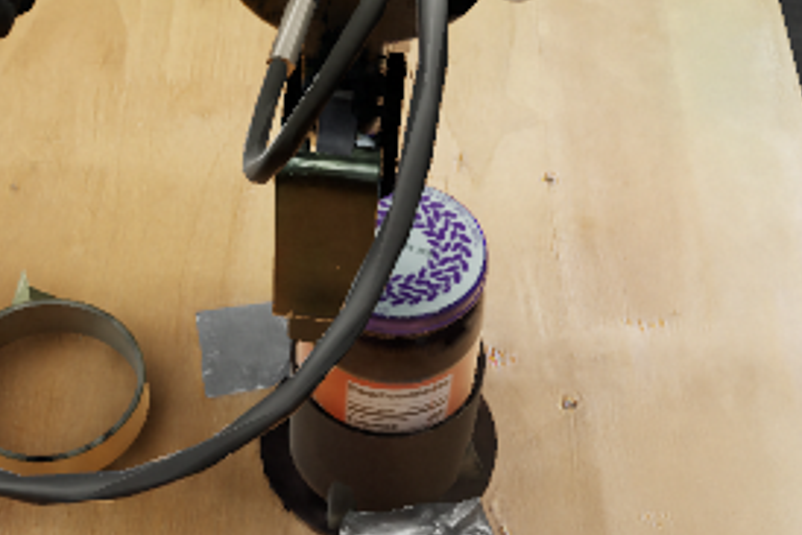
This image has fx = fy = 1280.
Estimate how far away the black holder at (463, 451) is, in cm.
57.1
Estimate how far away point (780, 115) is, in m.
0.713
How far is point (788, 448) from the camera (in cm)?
58.5
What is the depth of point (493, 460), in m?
0.563
